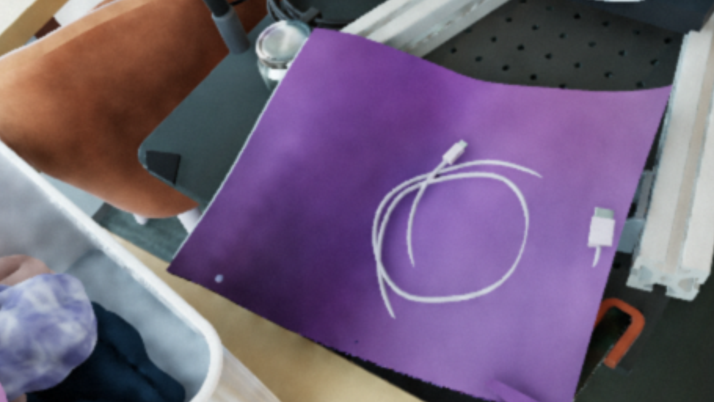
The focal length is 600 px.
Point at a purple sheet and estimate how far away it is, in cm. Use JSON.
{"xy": [294, 168], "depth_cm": 43.4}
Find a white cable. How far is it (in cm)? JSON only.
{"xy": [455, 149], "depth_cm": 43.3}
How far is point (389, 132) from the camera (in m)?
0.447
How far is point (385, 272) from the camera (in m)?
0.410
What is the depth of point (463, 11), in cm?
51.8
